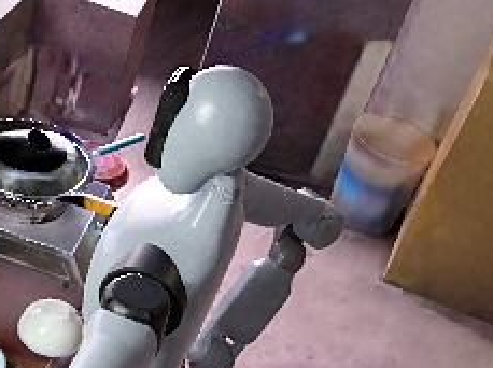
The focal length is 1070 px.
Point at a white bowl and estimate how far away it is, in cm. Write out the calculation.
Location: (59, 338)
Edges: (50, 299), (50, 357)
Size in pixels = 357 − 299 = 58 px
Physical size ≈ 12.3 cm
Depth = focal length × physical size ÷ size in pixels = 1070 × 12.3 ÷ 58 = 226.9 cm
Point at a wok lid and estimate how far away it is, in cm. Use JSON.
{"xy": [16, 166], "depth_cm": 235.9}
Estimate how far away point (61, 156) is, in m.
2.395
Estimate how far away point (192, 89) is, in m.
1.547
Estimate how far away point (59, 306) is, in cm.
226.7
